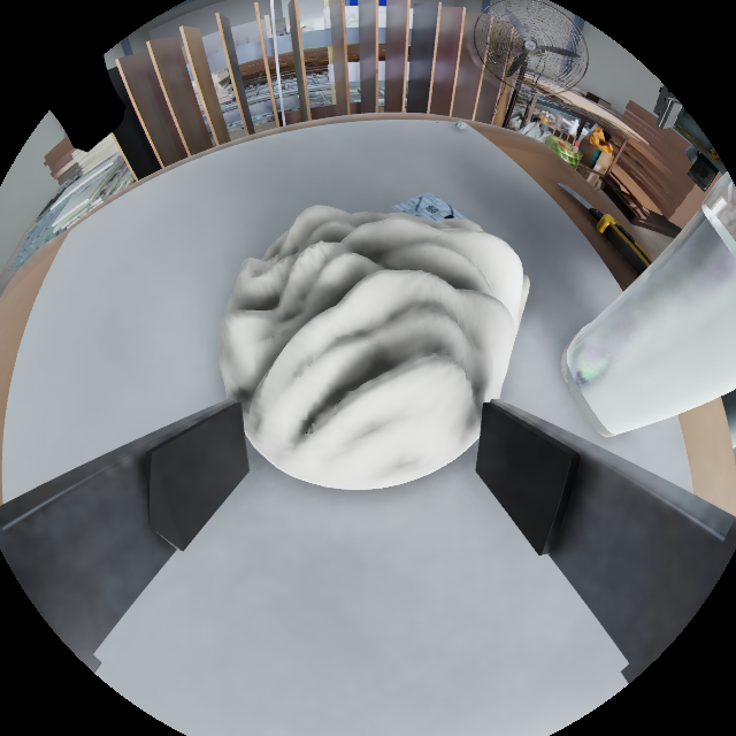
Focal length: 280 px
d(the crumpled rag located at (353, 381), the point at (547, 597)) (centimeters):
14.6
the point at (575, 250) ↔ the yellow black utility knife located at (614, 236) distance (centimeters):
10.5
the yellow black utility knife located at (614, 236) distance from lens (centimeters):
19.6
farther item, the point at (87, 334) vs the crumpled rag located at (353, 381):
point at (87, 334)
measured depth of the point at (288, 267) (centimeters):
10.9
